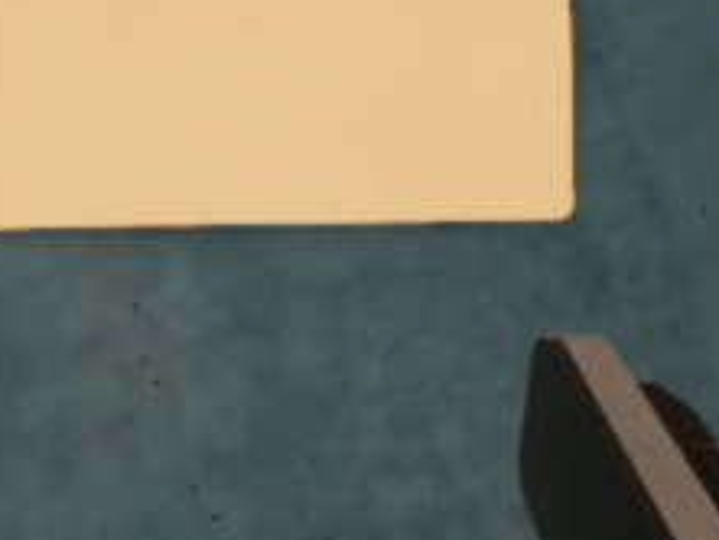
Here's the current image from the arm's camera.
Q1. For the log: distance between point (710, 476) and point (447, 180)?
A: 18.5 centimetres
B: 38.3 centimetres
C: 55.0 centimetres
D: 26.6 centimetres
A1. A

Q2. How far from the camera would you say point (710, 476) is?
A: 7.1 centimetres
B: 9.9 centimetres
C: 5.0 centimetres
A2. B

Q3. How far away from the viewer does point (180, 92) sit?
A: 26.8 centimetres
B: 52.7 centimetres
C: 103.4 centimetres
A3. A

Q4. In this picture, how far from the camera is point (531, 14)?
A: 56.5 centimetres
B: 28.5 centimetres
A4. B

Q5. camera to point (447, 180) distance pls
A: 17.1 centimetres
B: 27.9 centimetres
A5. B

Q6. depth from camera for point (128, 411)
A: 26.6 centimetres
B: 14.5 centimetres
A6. A

